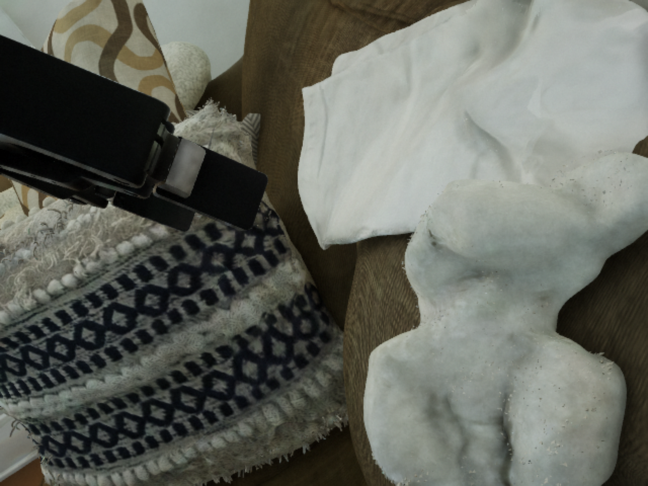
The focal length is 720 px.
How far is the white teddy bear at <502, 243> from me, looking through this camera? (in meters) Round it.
Around 0.32 meters.
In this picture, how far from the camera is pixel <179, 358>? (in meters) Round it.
0.84 meters from the camera.
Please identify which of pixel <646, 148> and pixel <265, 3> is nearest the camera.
The nearer one is pixel <646, 148>.
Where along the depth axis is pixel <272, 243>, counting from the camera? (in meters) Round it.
It's roughly 0.84 meters from the lens.
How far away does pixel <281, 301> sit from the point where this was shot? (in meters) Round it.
It's roughly 0.85 meters from the lens.
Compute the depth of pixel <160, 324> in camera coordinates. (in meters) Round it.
Somewhere near 0.82 meters.
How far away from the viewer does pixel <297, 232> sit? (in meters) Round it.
Estimated at 0.89 meters.
